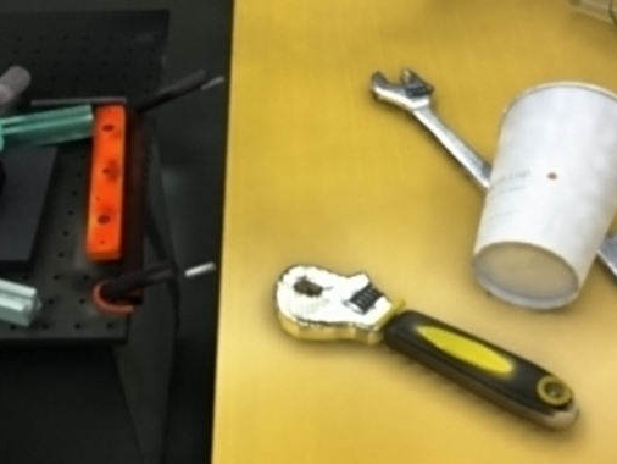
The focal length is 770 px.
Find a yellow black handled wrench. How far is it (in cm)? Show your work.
Pixel: (432, 347)
Edge pixels: (274, 283), (575, 396)
Size in pixels = √((575 − 274)² + (396 − 283)²) = 322 px
Actual size ≈ 16.6 cm
Depth = focal length × actual size / size in pixels = 770 × 16.6 / 322 = 39.7 cm
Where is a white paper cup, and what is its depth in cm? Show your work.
Pixel: (565, 175)
Edge pixels: (494, 295), (597, 88)
Size in pixels = √((597 − 494)² + (295 − 88)²) = 231 px
Actual size ≈ 12.8 cm
Depth = focal length × actual size / size in pixels = 770 × 12.8 / 231 = 42.7 cm
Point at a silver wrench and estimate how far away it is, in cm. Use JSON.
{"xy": [422, 92], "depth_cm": 55.1}
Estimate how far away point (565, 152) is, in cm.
41.7
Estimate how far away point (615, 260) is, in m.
0.46
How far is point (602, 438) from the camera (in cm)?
38.8
